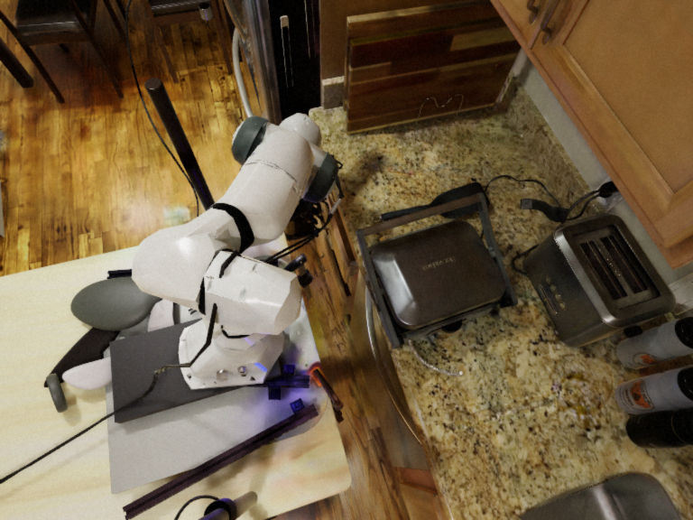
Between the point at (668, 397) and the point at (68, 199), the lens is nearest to the point at (668, 397).
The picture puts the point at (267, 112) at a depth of 137.5 centimeters.
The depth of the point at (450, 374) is 96.3 centimeters.
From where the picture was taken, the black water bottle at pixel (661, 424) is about 86.0 centimeters away.
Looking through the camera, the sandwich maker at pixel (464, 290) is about 94.6 centimeters away.
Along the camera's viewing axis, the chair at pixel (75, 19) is 216.0 centimeters out.
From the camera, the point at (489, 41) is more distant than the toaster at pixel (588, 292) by 22.7 centimeters.
